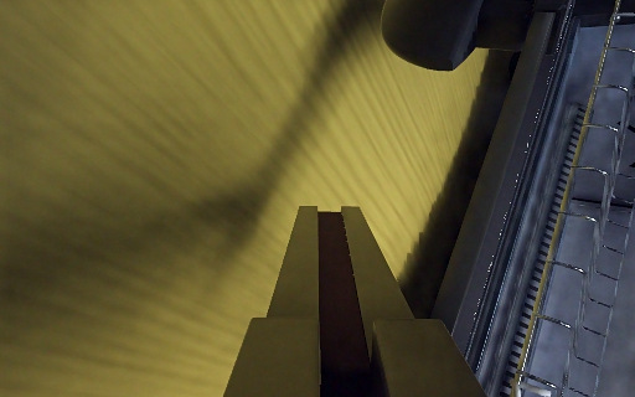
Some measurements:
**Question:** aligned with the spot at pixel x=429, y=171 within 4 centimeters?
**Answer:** no

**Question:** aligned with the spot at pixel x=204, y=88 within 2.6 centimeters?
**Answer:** no

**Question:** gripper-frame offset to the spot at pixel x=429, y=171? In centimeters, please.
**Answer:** right by 5.5 centimeters / down by 1.3 centimeters / forward by 12.4 centimeters

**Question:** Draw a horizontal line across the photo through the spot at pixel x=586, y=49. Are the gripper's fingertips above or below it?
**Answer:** below

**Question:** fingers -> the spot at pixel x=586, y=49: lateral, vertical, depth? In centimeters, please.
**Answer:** right by 17.9 centimeters / up by 5.1 centimeters / forward by 21.1 centimeters

